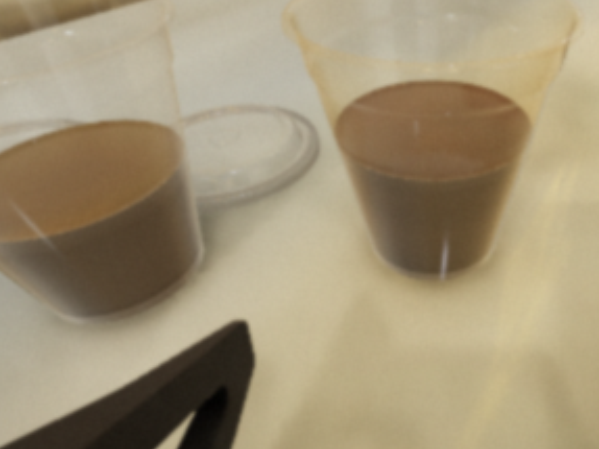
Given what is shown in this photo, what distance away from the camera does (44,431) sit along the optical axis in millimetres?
82

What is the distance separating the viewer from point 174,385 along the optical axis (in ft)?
0.31

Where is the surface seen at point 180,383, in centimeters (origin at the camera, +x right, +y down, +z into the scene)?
(-1.8, 2.8, 9.5)

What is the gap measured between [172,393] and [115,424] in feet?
0.04

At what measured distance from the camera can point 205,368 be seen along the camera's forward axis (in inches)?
4.05

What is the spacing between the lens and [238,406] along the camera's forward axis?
0.12m

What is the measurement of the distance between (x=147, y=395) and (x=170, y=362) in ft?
0.04

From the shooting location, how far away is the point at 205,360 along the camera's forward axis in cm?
10.3

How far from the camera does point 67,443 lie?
0.254 ft

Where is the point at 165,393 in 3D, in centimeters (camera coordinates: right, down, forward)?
(-2.0, 2.8, 9.1)

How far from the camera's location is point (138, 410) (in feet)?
0.28

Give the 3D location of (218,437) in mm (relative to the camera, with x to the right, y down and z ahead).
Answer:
(-14, 44, 110)

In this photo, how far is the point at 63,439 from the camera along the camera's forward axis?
0.08 m

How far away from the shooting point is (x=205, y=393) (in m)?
0.10
